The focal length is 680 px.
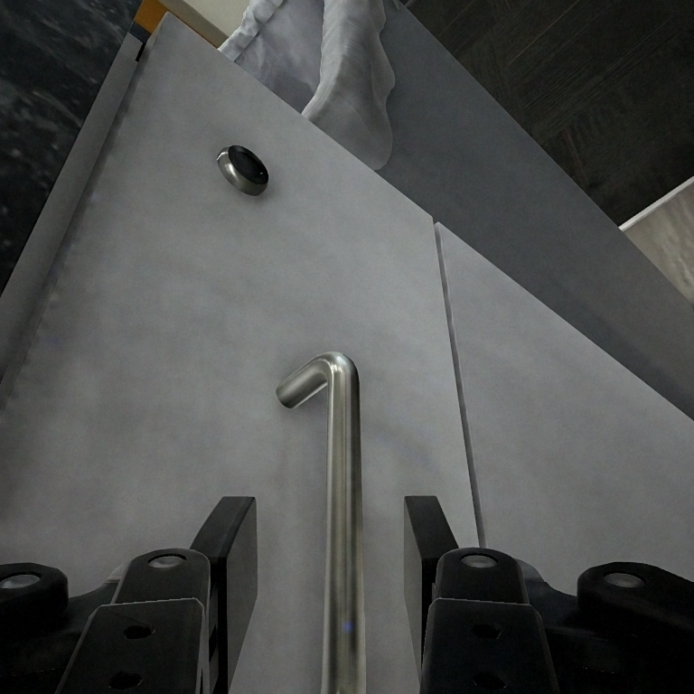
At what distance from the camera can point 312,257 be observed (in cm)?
26.9

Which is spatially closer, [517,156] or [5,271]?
[5,271]

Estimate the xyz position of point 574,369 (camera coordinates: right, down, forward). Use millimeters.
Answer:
(134, 13, 402)

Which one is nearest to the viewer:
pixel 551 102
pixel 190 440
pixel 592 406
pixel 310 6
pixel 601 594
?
pixel 601 594

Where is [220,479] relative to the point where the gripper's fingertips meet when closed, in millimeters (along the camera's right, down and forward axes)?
(-30, -6, 39)

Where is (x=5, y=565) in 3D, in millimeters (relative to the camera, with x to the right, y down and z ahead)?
(-48, 31, 96)

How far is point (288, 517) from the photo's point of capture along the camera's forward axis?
0.19 metres

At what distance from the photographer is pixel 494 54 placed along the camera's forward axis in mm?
1778

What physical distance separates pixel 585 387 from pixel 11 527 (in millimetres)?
333

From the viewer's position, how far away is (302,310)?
0.25 metres

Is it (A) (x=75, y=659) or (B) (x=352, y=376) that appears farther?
(B) (x=352, y=376)

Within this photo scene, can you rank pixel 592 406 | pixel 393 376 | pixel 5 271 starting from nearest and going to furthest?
pixel 5 271, pixel 393 376, pixel 592 406

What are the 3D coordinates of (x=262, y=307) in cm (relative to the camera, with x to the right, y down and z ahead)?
(-2.9, -1.3, 23.1)

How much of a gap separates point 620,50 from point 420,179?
3.693ft

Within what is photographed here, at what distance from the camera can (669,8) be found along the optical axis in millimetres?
1323

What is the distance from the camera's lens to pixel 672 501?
1.312ft

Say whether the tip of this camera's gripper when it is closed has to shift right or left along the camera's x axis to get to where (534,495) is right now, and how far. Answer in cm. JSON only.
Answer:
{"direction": "right", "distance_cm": 8.4}

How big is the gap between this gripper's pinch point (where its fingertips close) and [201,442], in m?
0.06

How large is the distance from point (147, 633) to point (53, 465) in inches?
3.73

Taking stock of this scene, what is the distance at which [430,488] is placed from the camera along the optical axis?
0.800ft

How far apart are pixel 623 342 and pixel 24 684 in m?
0.63

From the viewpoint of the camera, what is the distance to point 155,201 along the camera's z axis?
0.728 feet

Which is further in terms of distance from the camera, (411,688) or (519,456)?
(519,456)

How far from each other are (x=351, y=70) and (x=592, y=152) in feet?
3.31

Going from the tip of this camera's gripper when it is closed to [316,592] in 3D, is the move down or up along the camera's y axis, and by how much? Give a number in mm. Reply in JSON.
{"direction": "down", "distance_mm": 25}

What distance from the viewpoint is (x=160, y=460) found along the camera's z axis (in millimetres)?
172

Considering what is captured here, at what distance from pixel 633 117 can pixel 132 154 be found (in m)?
1.25
